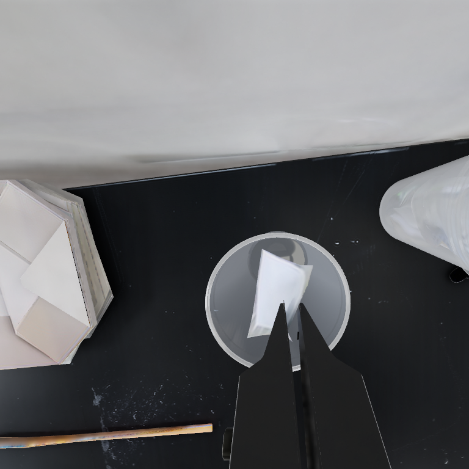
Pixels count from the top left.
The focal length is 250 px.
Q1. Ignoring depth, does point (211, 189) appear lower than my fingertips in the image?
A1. No.

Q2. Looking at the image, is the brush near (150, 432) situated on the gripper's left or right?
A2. The brush near (150, 432)? left.

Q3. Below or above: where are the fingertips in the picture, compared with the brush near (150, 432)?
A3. In the picture, the fingertips are above the brush near (150, 432).

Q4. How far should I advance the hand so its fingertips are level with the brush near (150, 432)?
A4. Around 7.4 cm forward.

